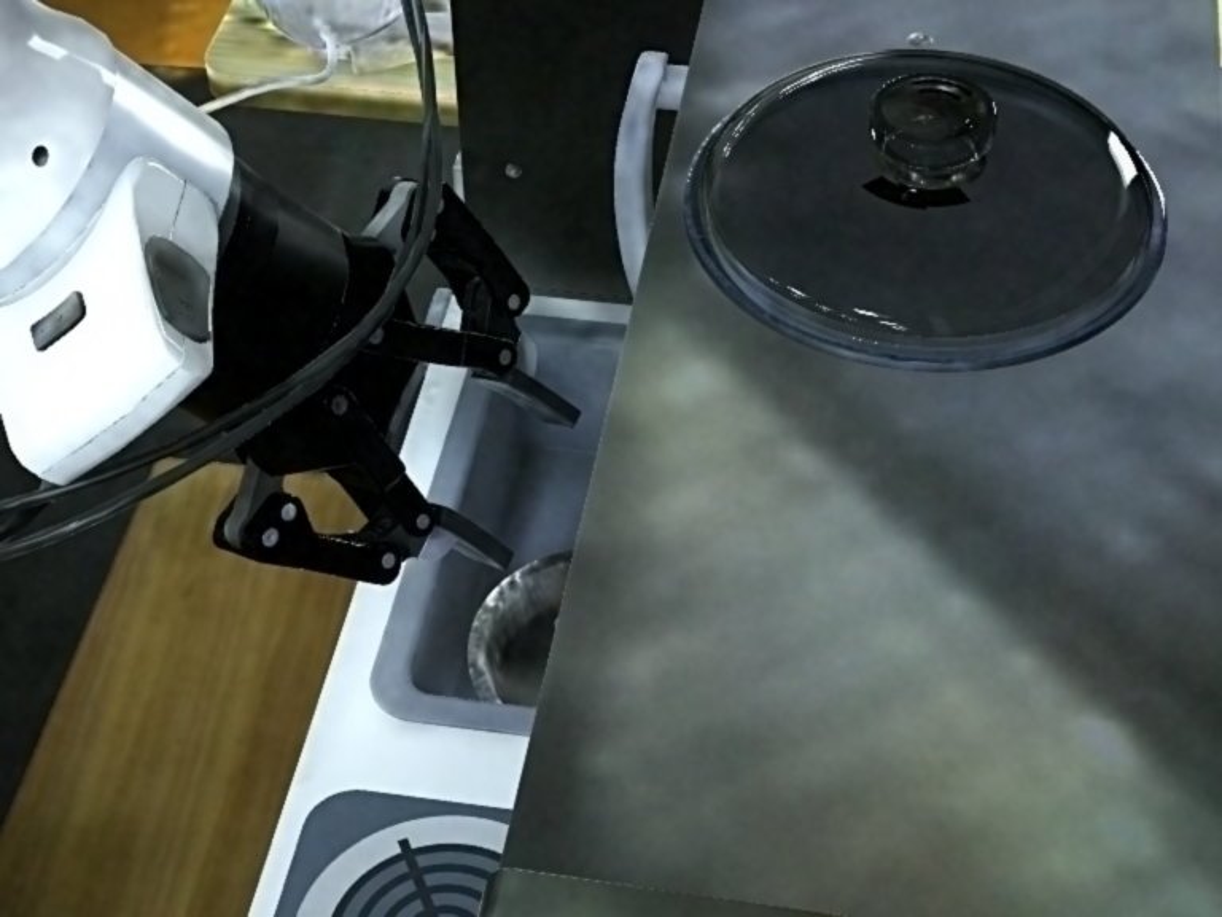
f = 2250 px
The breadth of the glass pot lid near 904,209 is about 12.1 centimeters.
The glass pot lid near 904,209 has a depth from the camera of 55.3 centimeters.
